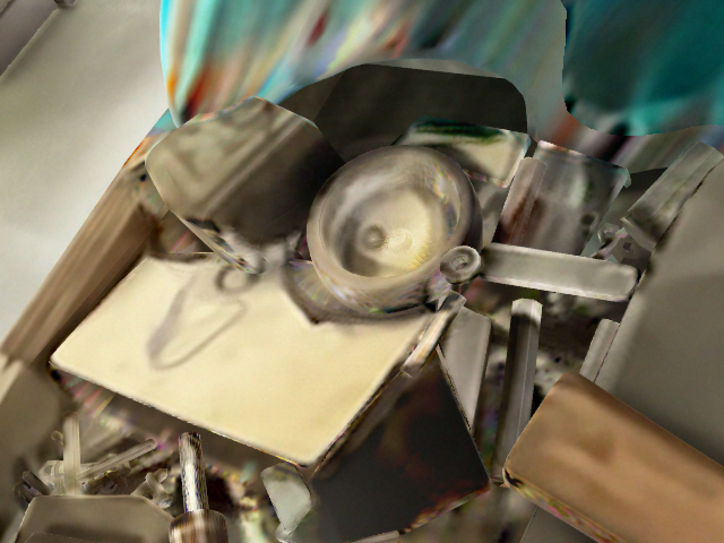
From the viewpoint of this photo, the brownish stepped cylinder at pixel (212, 523) is 25.7 centimeters away.
The range from the camera to the spot at (243, 342) is 29.0 centimeters.
The direct distance between the flat grey bar at pixel (591, 269) and the cream rectangular board at pixel (316, 350) works out to 8.0 centimeters.
The camera is separated from the cream rectangular board at pixel (316, 350) by 27.8 centimeters.
